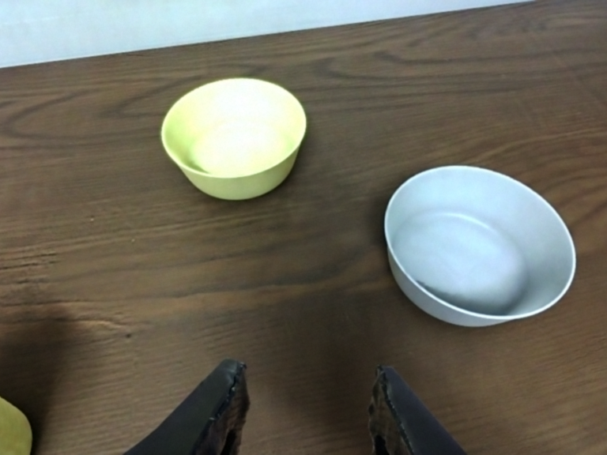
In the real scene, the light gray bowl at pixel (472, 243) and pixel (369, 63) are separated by 25 centimeters, point to point.
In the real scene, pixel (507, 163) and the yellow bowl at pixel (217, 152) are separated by 26 centimeters, point to point.
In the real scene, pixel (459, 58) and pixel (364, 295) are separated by 32 centimeters, point to point.
